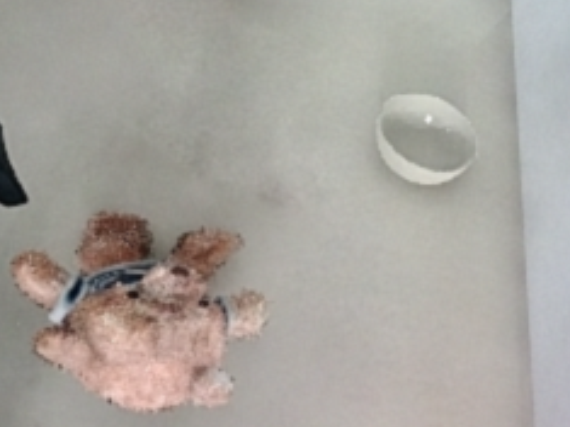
Along the camera's viewing axis, the white bowl at (x=423, y=141) is 1.09 metres out.
Along the camera's viewing axis, the brown teddy bear at (x=134, y=353) is 0.66 metres out.
Along the camera's viewing axis, pixel (x=202, y=158) is 1.01 metres out.
Along the camera's viewing axis, pixel (x=120, y=382) is 0.68 metres out.
